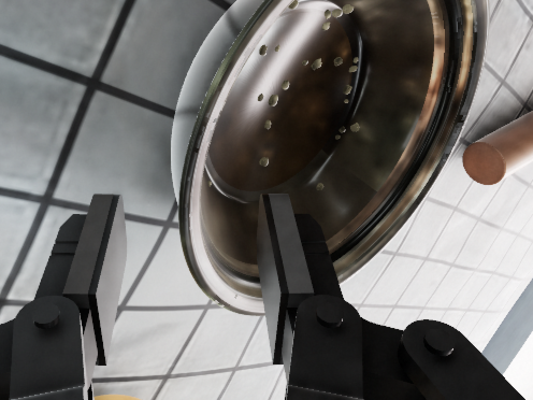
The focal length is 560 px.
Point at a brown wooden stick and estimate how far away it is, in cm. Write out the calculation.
Position in the image: (484, 158)
Opposite edges: (499, 129), (521, 168)
Size in pixels = √((521 - 499)² + (168 - 129)²) = 45 px
Actual size ≈ 2.5 cm
Distance from the camera = focal length · actual size / size in pixels = 560 · 2.5 / 45 = 31.1 cm
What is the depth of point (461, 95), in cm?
20.6
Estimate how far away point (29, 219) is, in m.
0.166
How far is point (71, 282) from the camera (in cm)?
11.3
